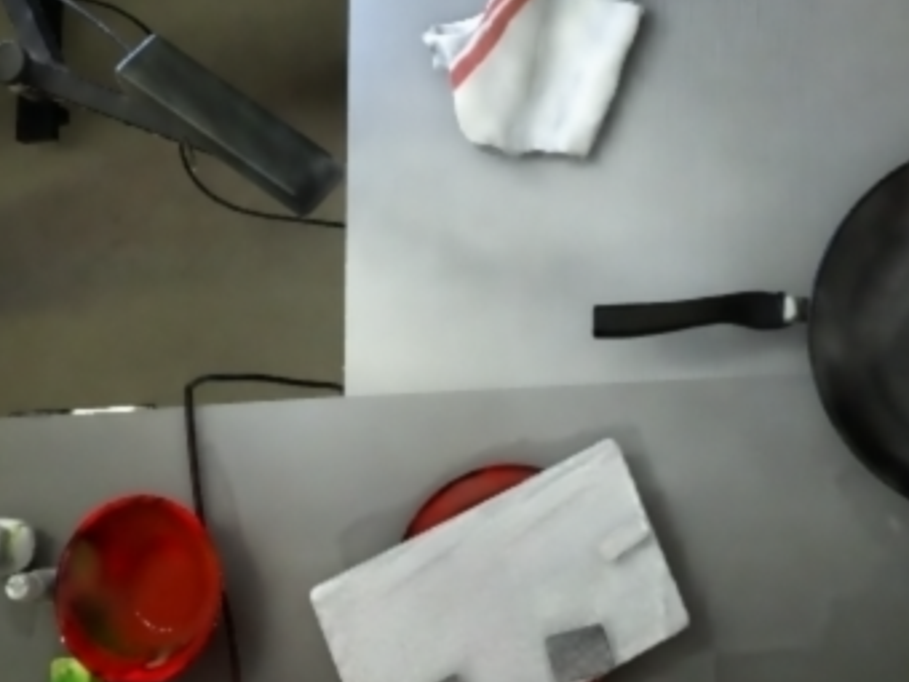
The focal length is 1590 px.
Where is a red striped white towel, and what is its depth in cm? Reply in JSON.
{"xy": [522, 84], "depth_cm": 144.7}
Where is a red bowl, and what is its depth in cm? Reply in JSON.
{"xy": [164, 568], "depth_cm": 147.8}
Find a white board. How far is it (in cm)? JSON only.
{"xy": [530, 629], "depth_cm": 134.8}
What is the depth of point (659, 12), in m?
1.451
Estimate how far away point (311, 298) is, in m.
2.503
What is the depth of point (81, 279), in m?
2.617
